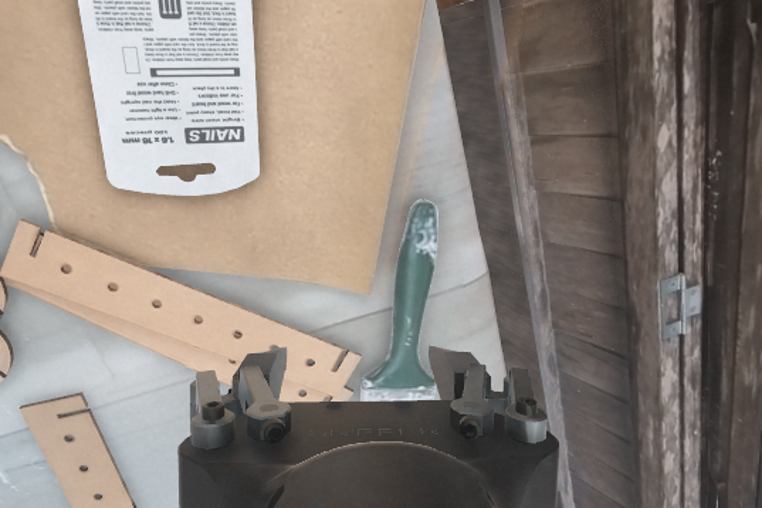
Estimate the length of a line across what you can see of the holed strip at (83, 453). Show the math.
Actual size ≈ 3.7 cm
Edge pixels: (51, 469), (106, 443)
Apparent size = √((106 - 51)² + (469 - 443)²) = 61 px
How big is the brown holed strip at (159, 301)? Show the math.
Actual size ≈ 19.6 cm
Edge pixels: (10, 246), (351, 372)
Apparent size = √((351 - 10)² + (372 - 246)²) = 364 px
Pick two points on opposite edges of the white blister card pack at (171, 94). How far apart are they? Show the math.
Actual size ≈ 7.4 cm
Edge pixels: (93, 98), (256, 91)
Apparent size = √((256 - 93)² + (98 - 91)²) = 163 px
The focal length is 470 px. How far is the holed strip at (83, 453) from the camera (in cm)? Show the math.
Distance = focal length × actual size / apparent size = 470 × 3.7 / 61 = 28.5 cm
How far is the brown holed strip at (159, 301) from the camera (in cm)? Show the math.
Distance = focal length × actual size / apparent size = 470 × 19.6 / 364 = 25.3 cm
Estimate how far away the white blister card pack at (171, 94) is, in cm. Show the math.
Distance = focal length × actual size / apparent size = 470 × 7.4 / 163 = 21.3 cm
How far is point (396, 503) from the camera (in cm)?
7.0
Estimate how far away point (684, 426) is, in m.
0.600
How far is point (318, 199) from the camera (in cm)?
25.6
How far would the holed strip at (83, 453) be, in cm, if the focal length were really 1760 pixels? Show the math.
Distance = focal length × actual size / apparent size = 1760 × 3.7 / 61 = 106.8 cm
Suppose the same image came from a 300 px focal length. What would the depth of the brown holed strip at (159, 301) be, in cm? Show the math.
Distance = focal length × actual size / apparent size = 300 × 19.6 / 364 = 16.2 cm
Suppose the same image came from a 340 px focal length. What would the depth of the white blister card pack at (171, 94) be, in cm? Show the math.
Distance = focal length × actual size / apparent size = 340 × 7.4 / 163 = 15.4 cm
